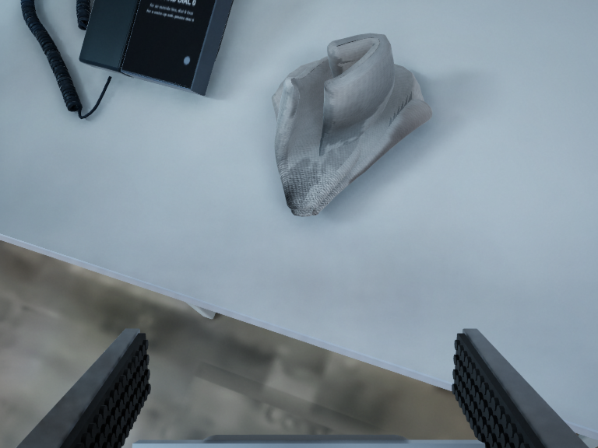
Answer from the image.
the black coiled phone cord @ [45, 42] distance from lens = 54 cm.
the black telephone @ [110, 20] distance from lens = 49 cm.
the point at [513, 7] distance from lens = 44 cm.
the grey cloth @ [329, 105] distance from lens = 37 cm.
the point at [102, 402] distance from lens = 14 cm.
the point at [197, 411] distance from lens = 115 cm.
